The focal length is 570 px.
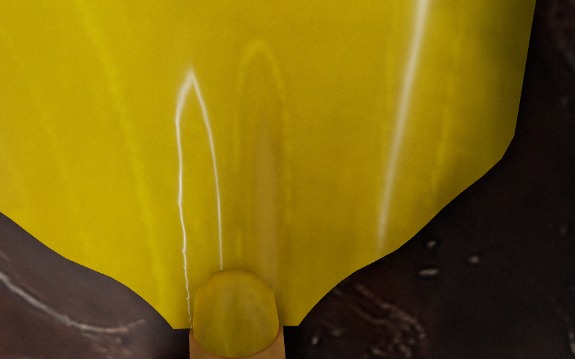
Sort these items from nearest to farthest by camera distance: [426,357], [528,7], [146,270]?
[528,7] < [146,270] < [426,357]

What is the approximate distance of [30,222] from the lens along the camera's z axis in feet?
0.252

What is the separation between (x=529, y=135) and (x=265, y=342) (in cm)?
4.9

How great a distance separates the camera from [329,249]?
8.4 centimetres

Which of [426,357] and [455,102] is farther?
[426,357]

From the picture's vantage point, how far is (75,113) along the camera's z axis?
75mm

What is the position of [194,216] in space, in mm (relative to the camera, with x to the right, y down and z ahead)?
(-13, 5, 82)

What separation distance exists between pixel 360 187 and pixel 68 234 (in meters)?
0.041

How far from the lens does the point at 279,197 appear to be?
82mm

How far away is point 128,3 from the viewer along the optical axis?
0.071 metres

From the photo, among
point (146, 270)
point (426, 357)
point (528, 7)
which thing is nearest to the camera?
point (528, 7)

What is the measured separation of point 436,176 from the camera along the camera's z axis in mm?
76

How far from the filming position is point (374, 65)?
75 mm

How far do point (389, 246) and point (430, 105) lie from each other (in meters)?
0.021

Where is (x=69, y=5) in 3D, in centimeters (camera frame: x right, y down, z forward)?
(-2.7, -2.1, 7.0)

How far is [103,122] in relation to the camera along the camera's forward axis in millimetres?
77

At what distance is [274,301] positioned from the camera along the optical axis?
0.086 metres

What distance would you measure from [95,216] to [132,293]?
21 millimetres

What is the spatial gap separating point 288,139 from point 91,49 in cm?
2.8

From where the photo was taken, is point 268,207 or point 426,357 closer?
point 268,207

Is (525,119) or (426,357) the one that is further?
(426,357)

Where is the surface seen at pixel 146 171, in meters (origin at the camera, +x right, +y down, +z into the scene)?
(-0.020, -0.001, 0.080)

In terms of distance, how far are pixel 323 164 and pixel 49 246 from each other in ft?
0.130
